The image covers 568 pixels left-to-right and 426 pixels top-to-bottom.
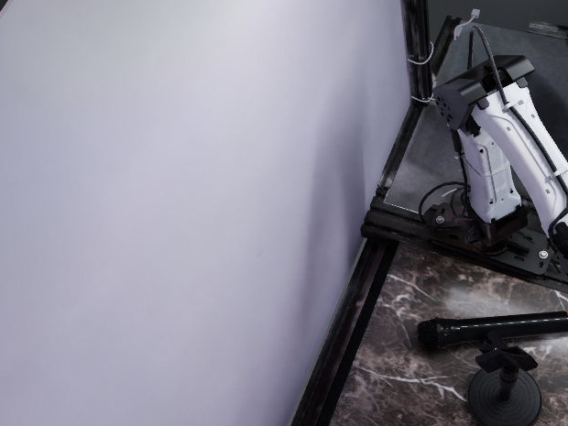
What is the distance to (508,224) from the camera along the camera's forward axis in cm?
116.3

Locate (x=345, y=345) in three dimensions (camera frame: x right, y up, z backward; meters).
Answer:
(0.107, -0.230, -1.333)

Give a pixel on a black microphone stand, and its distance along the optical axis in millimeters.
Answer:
(505,413), 1175 millimeters

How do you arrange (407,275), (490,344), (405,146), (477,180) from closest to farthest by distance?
(490,344) → (477,180) → (407,275) → (405,146)

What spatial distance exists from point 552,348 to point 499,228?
224mm

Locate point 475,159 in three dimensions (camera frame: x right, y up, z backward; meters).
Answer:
(0.266, 0.074, -1.071)

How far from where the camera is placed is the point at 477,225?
118.1 cm

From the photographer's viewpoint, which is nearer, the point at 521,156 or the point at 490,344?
the point at 521,156

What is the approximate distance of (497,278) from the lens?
1292 mm

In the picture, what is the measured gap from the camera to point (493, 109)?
0.912 metres

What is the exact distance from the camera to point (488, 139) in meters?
1.033

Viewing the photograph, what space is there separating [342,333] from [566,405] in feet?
1.248

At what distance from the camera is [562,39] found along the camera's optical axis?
4.834 ft

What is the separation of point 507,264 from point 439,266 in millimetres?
113

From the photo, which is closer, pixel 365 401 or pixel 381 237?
pixel 365 401

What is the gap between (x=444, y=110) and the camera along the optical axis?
1.014 m

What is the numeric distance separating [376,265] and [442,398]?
0.895 feet

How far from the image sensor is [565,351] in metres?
1.217
